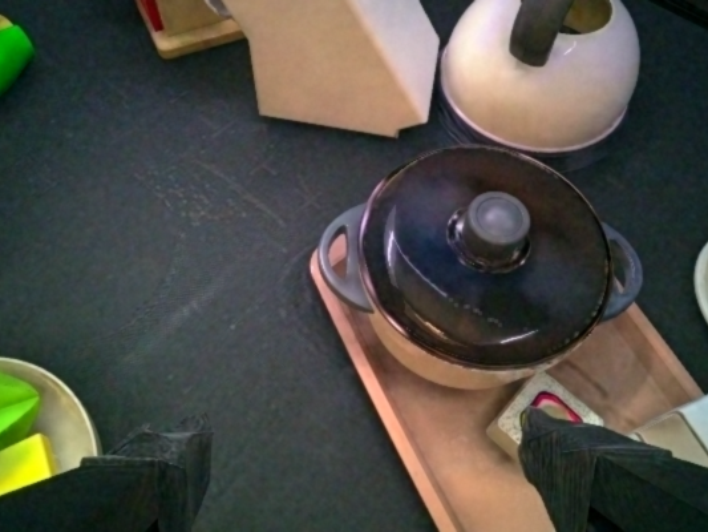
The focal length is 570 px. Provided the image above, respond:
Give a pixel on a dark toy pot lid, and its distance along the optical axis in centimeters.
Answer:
[474,286], 24.4 centimeters

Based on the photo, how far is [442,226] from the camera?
0.257m

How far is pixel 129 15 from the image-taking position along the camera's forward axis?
0.412m

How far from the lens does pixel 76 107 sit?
0.371 metres

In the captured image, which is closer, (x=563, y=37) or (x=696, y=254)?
(x=563, y=37)

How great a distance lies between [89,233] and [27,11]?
0.669ft

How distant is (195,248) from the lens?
1.075ft

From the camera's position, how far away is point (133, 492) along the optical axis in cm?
8.3

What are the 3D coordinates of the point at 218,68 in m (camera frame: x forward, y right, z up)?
(0.392, -0.094, 0.137)

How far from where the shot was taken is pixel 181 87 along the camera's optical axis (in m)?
0.383

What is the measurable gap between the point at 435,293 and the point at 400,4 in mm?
186

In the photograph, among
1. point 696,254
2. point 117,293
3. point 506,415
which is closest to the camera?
point 506,415

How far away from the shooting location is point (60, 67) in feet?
1.267

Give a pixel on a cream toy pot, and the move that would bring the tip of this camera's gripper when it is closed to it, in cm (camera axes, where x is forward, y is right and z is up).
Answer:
(350, 228), offset (15.5, -0.5, 5.3)

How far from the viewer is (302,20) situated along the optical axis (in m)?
0.297

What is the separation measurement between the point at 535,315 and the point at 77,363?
0.750ft

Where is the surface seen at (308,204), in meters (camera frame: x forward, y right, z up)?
(0.345, -0.028, 0.037)

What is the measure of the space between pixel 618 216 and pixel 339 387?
0.659ft

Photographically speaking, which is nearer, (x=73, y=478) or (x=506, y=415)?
(x=73, y=478)
